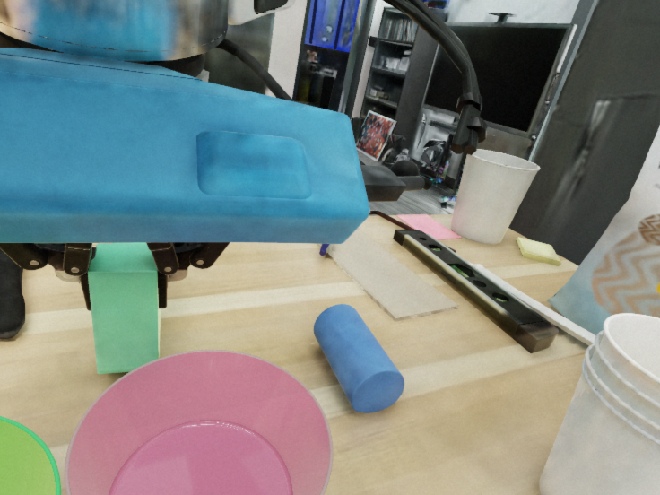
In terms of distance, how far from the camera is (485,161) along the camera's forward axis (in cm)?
57.7

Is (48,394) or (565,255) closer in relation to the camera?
(48,394)

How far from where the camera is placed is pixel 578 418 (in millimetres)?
230

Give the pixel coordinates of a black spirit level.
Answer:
(508, 315)

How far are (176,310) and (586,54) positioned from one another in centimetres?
89.5

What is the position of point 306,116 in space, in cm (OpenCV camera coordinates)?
(-0.7, -3.9, 12.5)

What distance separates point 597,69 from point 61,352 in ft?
3.175

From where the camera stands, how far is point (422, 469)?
26.0 cm

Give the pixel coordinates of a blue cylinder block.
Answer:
(377, 390)

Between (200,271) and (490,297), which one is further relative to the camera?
(490,297)

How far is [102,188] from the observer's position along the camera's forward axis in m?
0.094

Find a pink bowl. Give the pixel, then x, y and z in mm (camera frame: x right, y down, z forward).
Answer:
(219, 439), at (-66, 114, 246)

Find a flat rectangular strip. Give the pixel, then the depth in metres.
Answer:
(382,279), 0.466 metres

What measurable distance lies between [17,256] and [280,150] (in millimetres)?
177

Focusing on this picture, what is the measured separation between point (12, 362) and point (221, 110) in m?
0.264

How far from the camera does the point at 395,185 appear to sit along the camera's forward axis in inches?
5.19

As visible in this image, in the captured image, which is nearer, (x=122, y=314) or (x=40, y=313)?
(x=122, y=314)

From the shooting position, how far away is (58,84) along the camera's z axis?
3.95 inches

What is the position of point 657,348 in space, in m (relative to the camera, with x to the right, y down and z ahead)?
(0.185, 0.057, 0.247)

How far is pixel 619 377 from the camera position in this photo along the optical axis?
20.4 centimetres

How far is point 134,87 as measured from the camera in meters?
0.108

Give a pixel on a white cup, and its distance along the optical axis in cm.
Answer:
(492, 179), 58.1 cm
